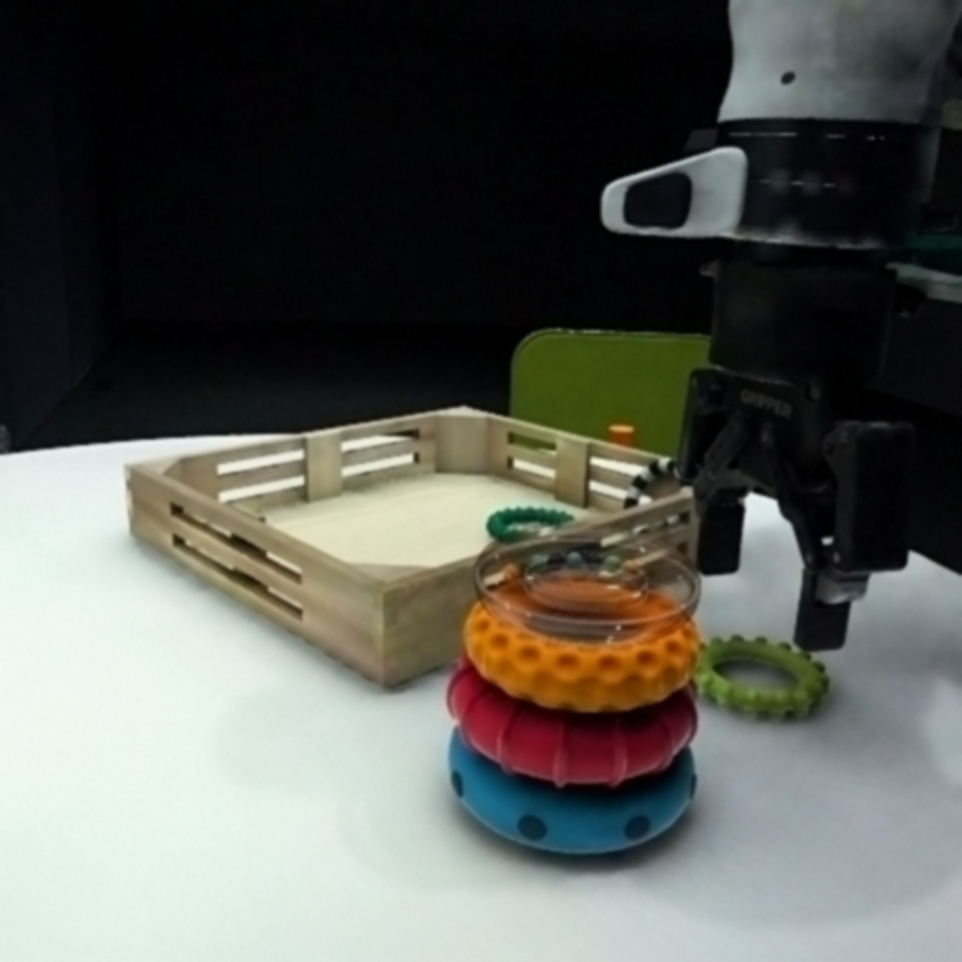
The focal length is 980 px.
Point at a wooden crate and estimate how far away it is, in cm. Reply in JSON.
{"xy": [382, 577], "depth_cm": 46.4}
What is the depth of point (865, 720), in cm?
45.0
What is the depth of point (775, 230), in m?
0.386
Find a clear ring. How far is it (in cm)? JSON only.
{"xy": [521, 579], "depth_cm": 34.0}
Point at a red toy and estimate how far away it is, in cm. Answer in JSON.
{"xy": [587, 748], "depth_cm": 33.4}
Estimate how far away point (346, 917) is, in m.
0.320
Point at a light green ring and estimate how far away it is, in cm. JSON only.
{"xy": [763, 699], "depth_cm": 44.9}
